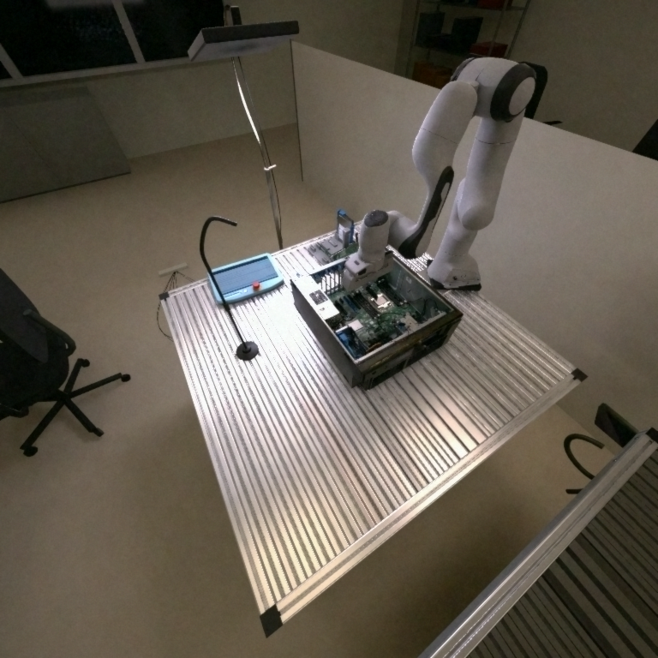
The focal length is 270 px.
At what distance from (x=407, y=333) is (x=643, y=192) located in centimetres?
113.7

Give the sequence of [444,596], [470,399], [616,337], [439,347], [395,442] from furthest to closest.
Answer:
[616,337] > [444,596] > [439,347] > [470,399] > [395,442]

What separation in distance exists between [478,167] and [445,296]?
1.642 ft

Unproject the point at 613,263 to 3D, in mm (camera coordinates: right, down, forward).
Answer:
(1281, -295, 1229)

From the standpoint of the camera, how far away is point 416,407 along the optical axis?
0.904 meters

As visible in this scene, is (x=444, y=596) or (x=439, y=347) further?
(x=444, y=596)

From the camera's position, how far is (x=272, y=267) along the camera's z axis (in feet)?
4.144

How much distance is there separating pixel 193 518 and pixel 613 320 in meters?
2.329

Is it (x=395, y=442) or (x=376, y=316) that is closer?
(x=395, y=442)

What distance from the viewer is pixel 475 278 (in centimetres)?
117.1

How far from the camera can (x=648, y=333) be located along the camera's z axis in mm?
1229

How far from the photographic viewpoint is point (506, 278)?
1.702 meters

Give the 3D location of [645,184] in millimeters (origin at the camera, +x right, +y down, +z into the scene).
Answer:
(1216, -555, 1050)

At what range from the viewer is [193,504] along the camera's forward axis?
1.468m

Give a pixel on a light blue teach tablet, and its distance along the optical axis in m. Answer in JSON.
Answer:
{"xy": [253, 277], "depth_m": 1.227}

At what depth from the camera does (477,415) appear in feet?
2.870

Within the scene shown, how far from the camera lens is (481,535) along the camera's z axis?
1377 mm

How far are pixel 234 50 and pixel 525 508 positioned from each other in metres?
2.352
